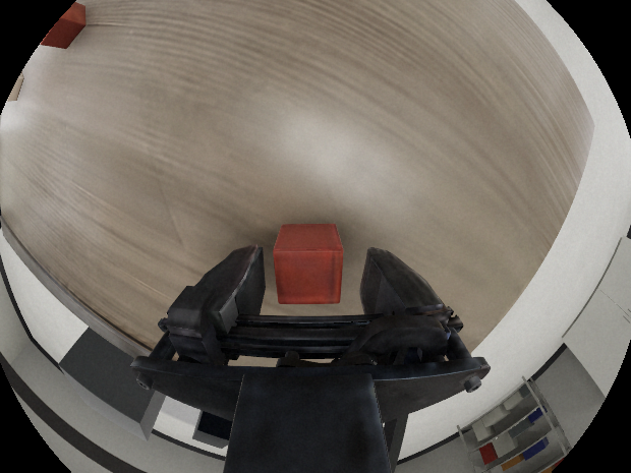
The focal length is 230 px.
what depth is the red cube seen at (308, 244) at
A rough figure will do.
about 4 inches
I want to know how far the red cube seen at (308, 244) is from pixel (396, 305). A rough figure will do.
about 2 inches
Of pixel (396, 305) and pixel (316, 243), which one is farther from the camera?
pixel (316, 243)
From the camera, how far is pixel (331, 326)? A rough figure will do.
about 3 inches
Do you think pixel (221, 284) or pixel (270, 399) is closer to the camera?
pixel (270, 399)
Please tell me the depth of pixel (320, 320) as seen from the camera. A rough figure will do.
about 3 inches
